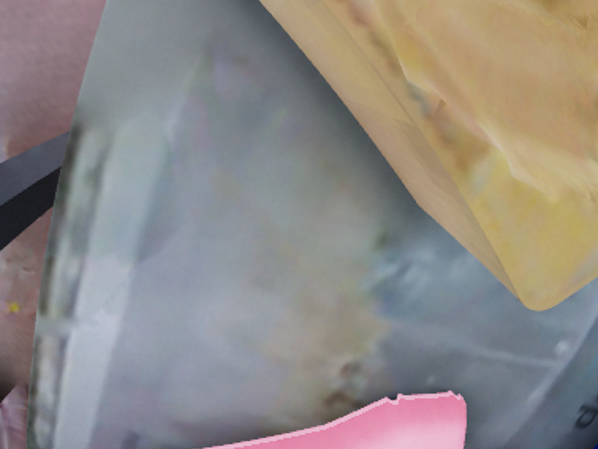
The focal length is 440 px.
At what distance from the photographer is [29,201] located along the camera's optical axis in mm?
305

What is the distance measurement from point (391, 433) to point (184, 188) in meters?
0.069

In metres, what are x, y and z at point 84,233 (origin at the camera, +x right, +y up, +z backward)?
(-0.040, -0.002, -0.076)

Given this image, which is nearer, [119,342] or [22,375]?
[119,342]

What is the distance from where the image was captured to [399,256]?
0.278ft

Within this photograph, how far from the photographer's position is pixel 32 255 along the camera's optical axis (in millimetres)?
794

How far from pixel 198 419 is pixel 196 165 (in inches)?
2.37

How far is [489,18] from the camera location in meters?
0.053

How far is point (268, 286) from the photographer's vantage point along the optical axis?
0.084 metres

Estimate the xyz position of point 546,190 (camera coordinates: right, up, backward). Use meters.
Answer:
(0.027, 0.003, -0.043)

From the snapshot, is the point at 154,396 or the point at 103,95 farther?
the point at 154,396

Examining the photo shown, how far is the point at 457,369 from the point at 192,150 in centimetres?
7.8

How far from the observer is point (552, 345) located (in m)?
0.101

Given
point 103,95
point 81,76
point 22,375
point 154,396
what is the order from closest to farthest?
point 103,95, point 154,396, point 81,76, point 22,375

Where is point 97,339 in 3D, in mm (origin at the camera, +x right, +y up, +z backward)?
(-42, -25, -84)

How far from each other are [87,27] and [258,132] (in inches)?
29.89

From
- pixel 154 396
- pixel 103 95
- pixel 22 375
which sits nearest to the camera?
pixel 103 95

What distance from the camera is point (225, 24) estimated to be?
0.066m

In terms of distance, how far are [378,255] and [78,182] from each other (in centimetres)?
5.8

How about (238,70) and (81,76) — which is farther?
(81,76)

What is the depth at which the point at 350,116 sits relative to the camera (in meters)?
0.074

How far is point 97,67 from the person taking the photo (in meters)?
0.065

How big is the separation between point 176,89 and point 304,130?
0.023 m
